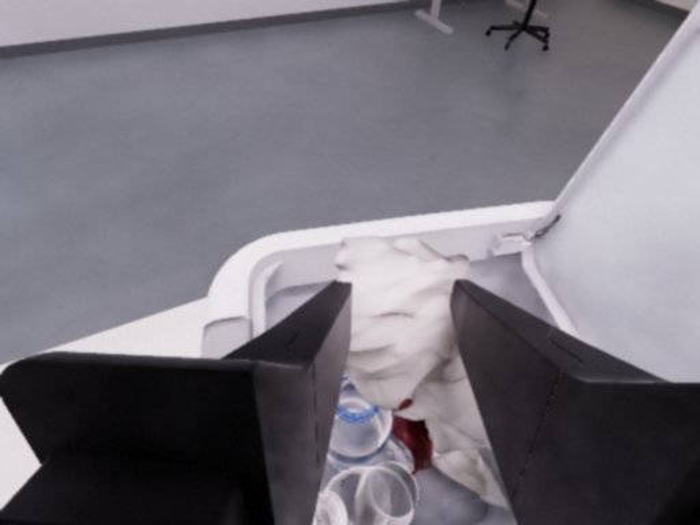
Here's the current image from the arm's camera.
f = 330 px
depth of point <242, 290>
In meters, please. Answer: 0.172 m
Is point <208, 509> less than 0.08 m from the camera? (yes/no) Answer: yes
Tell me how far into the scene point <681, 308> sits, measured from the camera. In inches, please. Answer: 5.6 in
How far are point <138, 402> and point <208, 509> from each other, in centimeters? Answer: 1.4 cm
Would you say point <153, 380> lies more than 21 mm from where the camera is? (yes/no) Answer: yes
